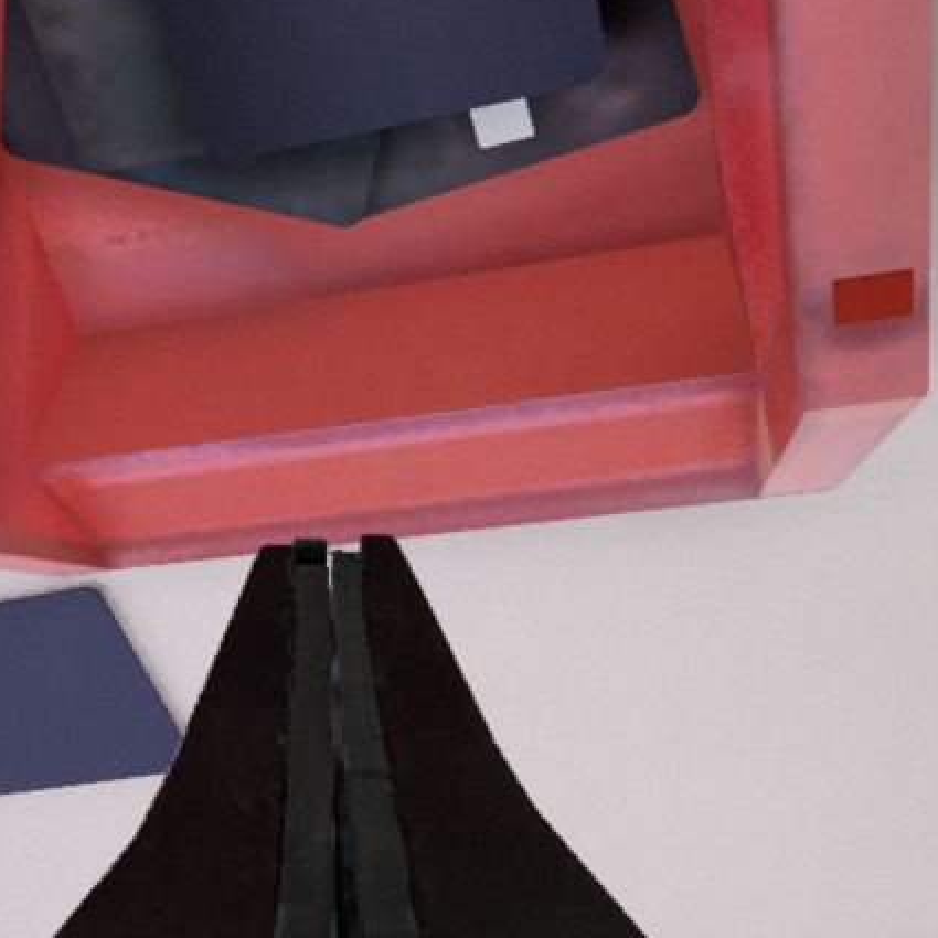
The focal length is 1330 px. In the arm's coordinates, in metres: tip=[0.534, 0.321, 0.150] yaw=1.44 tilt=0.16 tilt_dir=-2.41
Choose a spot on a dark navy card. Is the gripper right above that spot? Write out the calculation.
Dark navy card: pixel (1, 727)
Spot straight below the gripper: (404, 112)
Gap right in the picture ≈ -0.080 m
Gap up in the picture ≈ -0.145 m
Picture right, in the arm's axes = (cos(yaw), sin(yaw)) = (cos(1.44), sin(1.44)) = (0.130, 0.991)
Picture up, in the arm's axes = (-sin(yaw), cos(yaw)) = (-0.991, 0.130)
Move = gap right × picture right + gap up × picture up = -0.080 × (0.130, 0.991) + (-0.145) × (-0.991, 0.130) = (0.133, -0.098) m
Goal = tip + move = (0.534, 0.321) + (0.133, -0.098) = (0.667, 0.223) m
Length of the move = √(0.133² + (-0.098)²) = 0.165 m
Lined up (within 0.02 m)? 0.165 ≥ 0.02, so no
